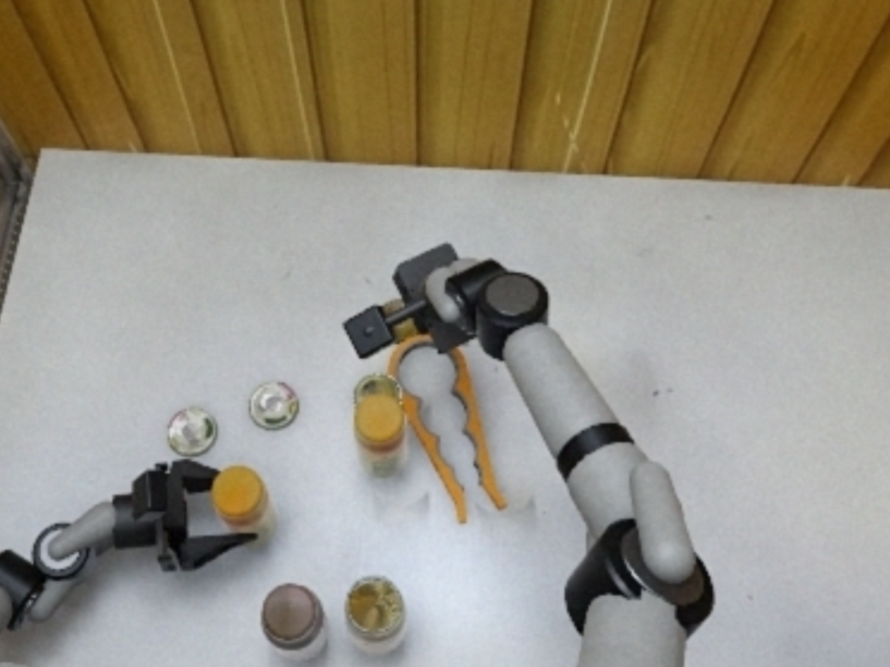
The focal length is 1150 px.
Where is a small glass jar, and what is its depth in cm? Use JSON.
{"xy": [381, 617], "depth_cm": 114.3}
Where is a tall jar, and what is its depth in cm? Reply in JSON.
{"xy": [245, 515], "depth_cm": 115.3}
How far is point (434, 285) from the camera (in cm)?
110.5
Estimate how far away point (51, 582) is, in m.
1.165
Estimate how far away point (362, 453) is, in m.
1.234
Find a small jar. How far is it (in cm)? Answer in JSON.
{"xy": [281, 622], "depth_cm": 111.6}
